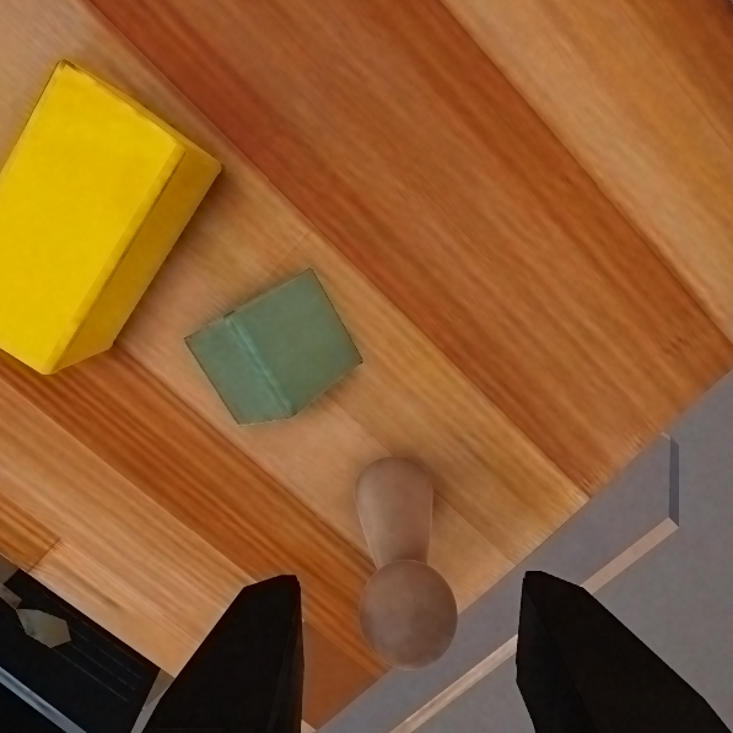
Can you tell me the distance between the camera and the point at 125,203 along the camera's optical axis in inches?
4.15

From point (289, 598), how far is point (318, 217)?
9.1cm

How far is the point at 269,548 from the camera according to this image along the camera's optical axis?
0.158 m

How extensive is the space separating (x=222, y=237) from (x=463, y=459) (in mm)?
92

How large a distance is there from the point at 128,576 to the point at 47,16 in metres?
0.154

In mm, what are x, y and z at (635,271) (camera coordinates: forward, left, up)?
(138, -73, 26)

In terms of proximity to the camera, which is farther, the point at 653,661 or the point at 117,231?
the point at 117,231

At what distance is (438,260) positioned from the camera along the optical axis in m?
0.137

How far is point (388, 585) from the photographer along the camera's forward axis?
0.326 ft

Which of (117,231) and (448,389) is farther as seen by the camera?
(448,389)

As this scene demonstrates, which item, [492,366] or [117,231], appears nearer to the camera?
[117,231]

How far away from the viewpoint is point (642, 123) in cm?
12.9

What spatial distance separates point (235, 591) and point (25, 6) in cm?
16.6

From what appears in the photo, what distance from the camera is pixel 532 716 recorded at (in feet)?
0.307

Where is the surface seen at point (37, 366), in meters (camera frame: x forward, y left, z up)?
(0.113, 0.073, 0.000)

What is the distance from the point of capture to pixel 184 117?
0.420 ft

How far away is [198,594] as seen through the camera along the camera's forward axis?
0.531 feet
